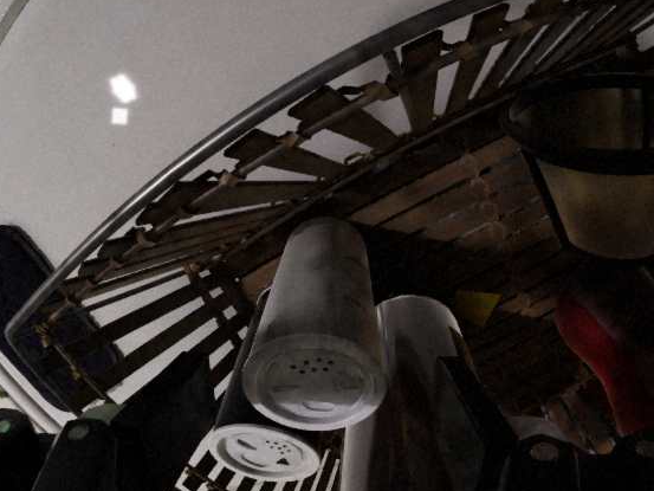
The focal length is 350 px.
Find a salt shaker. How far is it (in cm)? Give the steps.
Pixel: (324, 278)
Endpoints: (265, 305), (379, 345)
Size in pixels = sqrt((379 - 265)^2 + (345 - 305)^2) = 121 px
True size: about 3.8 cm
Depth = focal length * true size / size in pixels = 350 * 3.8 / 121 = 11.0 cm
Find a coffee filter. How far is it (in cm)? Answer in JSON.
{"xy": [577, 130], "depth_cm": 14.2}
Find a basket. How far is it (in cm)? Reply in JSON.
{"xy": [358, 124], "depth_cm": 9.4}
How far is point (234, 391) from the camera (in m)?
0.12
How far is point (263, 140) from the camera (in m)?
0.07
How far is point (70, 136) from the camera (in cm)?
15.5
